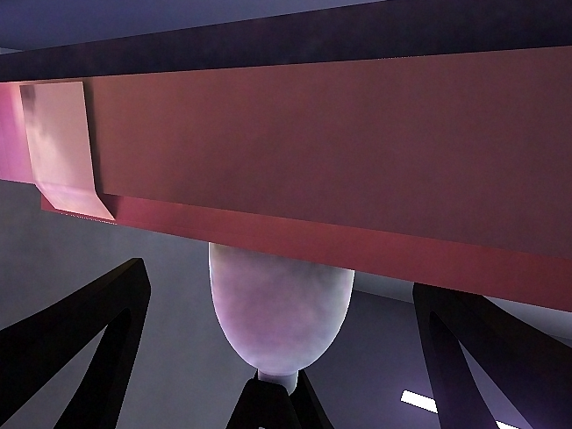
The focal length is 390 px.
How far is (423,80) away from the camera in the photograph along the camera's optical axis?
0.170 feet

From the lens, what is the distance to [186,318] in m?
0.343

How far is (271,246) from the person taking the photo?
2.80 inches

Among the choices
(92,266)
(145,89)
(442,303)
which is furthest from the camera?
(92,266)

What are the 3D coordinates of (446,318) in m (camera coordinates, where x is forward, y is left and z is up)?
(0.093, -0.038, -0.025)

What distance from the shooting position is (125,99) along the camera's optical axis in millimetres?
77

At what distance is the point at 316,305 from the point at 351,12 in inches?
11.91

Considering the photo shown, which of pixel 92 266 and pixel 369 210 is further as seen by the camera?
pixel 92 266

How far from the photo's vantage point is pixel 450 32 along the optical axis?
0.999 ft

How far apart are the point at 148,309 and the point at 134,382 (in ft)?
0.184

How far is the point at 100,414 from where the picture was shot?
3.71 inches

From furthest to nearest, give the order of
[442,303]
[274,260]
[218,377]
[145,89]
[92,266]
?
[218,377] → [92,266] → [274,260] → [442,303] → [145,89]

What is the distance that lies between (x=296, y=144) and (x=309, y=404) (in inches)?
5.00

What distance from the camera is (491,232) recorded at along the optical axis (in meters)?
0.052

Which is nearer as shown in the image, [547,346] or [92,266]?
[547,346]

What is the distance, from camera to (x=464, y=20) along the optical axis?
0.298 metres

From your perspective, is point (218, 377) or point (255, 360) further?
point (218, 377)

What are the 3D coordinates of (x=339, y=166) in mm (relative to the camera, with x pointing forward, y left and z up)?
(60, -8, 8)

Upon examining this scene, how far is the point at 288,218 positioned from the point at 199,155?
21 millimetres

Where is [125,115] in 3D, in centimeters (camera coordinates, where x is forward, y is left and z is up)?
(7.8, 3.3, 2.0)

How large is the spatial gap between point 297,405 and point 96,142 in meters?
0.127

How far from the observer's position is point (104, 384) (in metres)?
0.098

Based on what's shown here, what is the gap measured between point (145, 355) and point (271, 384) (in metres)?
0.203
